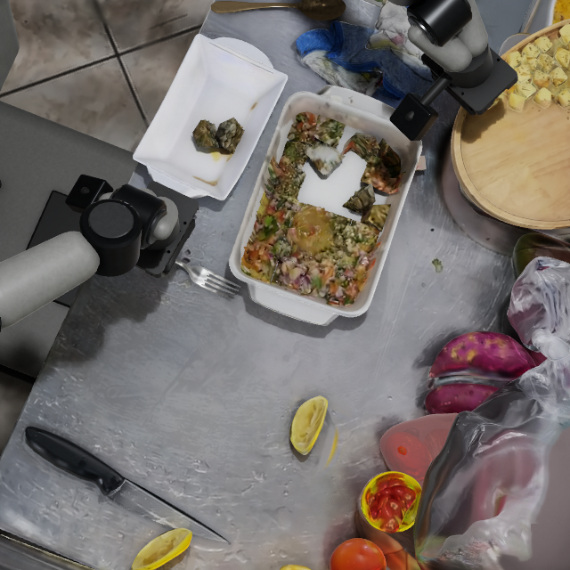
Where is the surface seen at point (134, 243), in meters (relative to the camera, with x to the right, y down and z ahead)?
(-0.155, -0.042, 1.343)

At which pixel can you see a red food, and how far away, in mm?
(388, 505), 1570 mm

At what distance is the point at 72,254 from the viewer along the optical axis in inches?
51.92

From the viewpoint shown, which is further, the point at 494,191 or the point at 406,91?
the point at 406,91

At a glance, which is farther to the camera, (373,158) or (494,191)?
(373,158)

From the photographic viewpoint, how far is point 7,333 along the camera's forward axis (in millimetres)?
2416

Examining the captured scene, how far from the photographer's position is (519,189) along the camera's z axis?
1.626 metres

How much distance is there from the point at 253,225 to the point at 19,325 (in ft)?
2.848

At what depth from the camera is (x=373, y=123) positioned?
1.722 m

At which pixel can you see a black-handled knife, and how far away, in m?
(49,443), 1.613 m

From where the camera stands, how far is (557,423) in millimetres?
1537

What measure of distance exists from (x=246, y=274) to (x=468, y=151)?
12.57 inches

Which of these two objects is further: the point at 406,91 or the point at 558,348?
the point at 406,91

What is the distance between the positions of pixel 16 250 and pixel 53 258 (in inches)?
46.28

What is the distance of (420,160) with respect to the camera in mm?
1752

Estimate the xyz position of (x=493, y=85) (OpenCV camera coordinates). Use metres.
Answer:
(0.241, -0.230, 1.515)

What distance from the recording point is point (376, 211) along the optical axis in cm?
171.1

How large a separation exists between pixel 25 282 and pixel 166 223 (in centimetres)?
18.5

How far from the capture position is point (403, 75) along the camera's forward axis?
1.765 meters

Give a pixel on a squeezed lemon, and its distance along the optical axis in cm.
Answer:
(316,411), 164.9 cm
